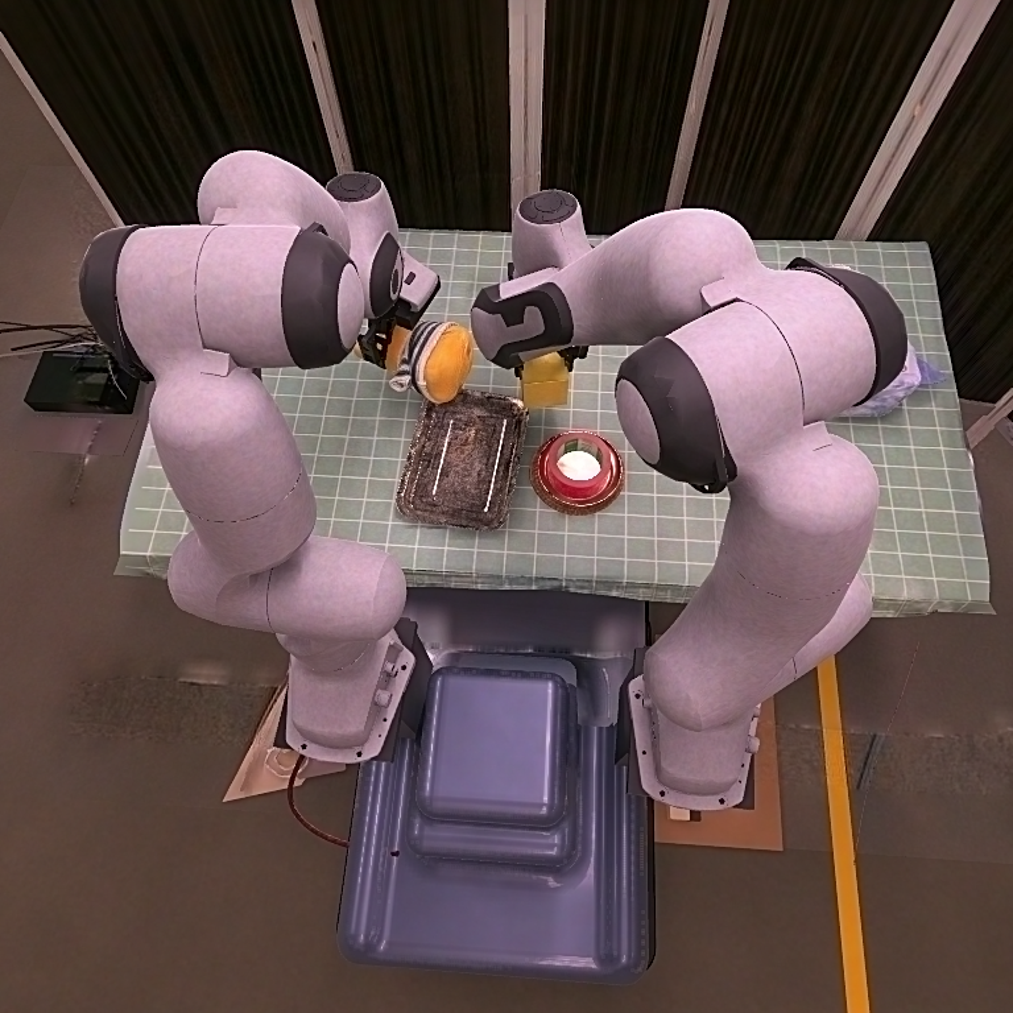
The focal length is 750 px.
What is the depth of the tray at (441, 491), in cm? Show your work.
True size ≈ 18.6 cm
Edges: (410, 447), (518, 469)
Size in the image = sqrt((518 - 410)^2 + (469 - 447)^2) = 110 px
Depth = focal length * true size / size in the image = 750 * 18.6 / 110 = 126.8 cm
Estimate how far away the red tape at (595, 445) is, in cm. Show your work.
True size ≈ 11.0 cm
Edges: (579, 431), (579, 498)
Size in the image = 498 - 431 = 67 px
Depth = focal length * true size / size in the image = 750 * 11.0 / 67 = 123.1 cm
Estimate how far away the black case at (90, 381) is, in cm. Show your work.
True size ≈ 29.7 cm
Edges: (31, 380), (139, 383)
Size in the image = sqrt((139 - 31)^2 + (383 - 380)^2) = 108 px
Depth = focal length * true size / size in the image = 750 * 29.7 / 108 = 206.2 cm
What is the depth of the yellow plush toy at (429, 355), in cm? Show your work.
True size ≈ 11.8 cm
Edges: (418, 392), (440, 321)
Size in the image = sqrt((440 - 418)^2 + (392 - 321)^2) = 74 px
Depth = focal length * true size / size in the image = 750 * 11.8 / 74 = 119.6 cm
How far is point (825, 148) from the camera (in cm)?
146.8
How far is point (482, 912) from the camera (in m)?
1.302
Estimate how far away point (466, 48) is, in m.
1.356
